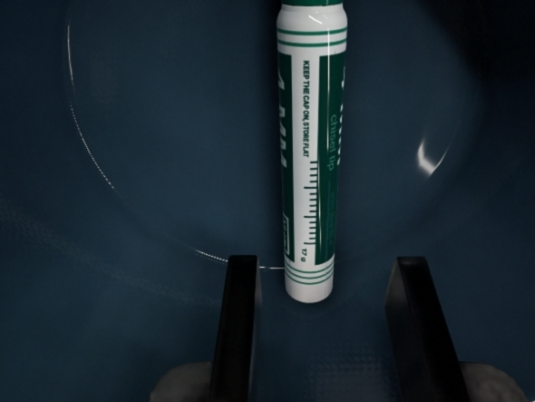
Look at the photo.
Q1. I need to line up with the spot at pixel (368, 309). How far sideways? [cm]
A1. right: 1.9 cm

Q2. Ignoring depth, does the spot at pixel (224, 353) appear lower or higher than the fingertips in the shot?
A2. lower

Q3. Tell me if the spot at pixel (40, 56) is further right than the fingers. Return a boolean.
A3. false

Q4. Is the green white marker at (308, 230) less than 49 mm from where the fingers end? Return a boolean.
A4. true

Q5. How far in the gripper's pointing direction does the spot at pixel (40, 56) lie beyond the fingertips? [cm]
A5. 3.6 cm

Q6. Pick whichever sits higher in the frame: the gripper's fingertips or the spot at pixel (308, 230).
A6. the spot at pixel (308, 230)

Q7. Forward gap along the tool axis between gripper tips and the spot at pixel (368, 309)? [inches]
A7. 0.6 in

